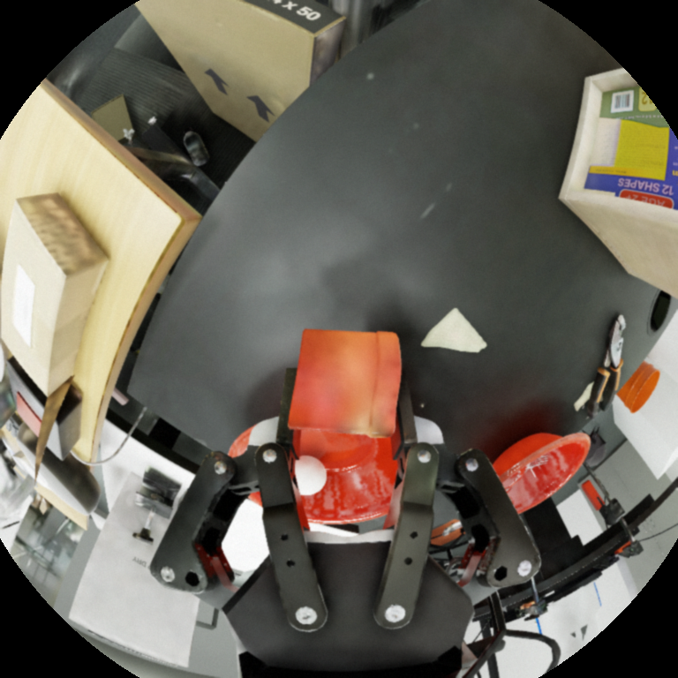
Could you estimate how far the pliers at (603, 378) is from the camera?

8.2 in

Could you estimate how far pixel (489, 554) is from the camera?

2.4 in

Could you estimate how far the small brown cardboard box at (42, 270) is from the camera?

3.6 in

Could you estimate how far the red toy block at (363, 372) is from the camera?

4.3 in

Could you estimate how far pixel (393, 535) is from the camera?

2.7 in

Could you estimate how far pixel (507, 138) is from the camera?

4.8 in

